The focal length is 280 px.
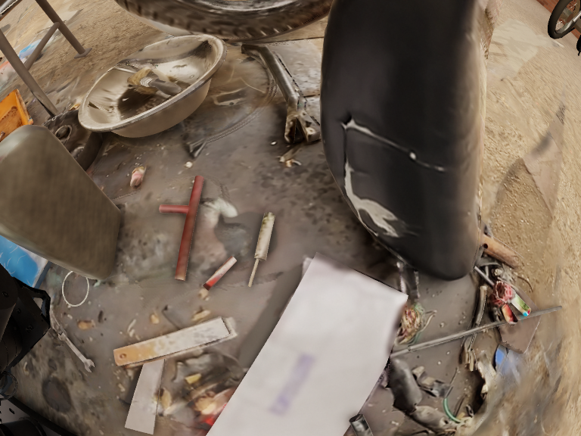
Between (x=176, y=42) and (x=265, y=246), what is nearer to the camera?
(x=265, y=246)

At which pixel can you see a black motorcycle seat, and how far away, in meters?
[408, 92], 0.199 meters

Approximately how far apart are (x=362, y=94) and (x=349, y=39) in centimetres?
4.9

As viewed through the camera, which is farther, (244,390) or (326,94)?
(244,390)

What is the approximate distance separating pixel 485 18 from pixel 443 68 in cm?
6.0

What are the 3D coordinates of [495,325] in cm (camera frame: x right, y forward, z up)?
(30.1, 30.6, -15.9)

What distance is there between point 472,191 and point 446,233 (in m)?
0.061

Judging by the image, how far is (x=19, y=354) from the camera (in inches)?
5.99

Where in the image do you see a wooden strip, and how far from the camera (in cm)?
(181, 341), 29.1 cm

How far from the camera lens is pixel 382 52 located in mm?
183

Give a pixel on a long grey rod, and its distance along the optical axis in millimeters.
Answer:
(430, 342), 294 millimeters

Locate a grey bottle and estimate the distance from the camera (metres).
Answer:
(46, 195), 0.183 metres

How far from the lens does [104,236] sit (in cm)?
29.8

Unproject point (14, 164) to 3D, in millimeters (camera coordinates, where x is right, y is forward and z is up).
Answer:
(-226, 142, 44)

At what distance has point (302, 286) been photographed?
335 mm

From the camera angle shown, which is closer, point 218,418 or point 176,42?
point 218,418

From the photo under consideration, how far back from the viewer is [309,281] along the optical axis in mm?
338

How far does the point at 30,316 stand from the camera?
0.532 feet

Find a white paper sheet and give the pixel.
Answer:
(335,351)

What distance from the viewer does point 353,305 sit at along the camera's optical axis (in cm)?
32.9

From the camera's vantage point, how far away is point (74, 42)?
47.2cm

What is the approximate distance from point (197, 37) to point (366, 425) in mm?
679
